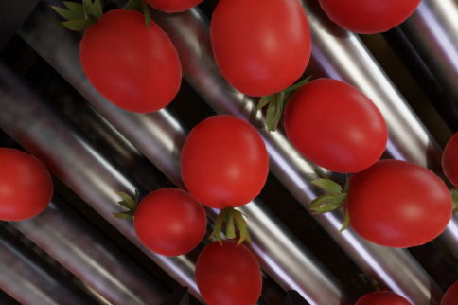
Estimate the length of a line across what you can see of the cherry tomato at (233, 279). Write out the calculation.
Actual span ≈ 2.7 cm
Endpoints: (197, 259), (260, 295)
Span in pixels = √((260 - 197)² + (295 - 259)²) = 73 px
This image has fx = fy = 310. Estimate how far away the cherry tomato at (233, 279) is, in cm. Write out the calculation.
Distance from the camera = focal length · actual span / span in pixels = 310 · 2.7 / 73 = 11.5 cm
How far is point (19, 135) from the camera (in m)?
0.111
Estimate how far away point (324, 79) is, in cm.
9.4
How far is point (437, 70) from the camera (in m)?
0.104
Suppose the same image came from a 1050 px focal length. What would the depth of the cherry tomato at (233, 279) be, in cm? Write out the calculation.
Distance from the camera = focal length · actual span / span in pixels = 1050 · 2.7 / 73 = 38.8 cm
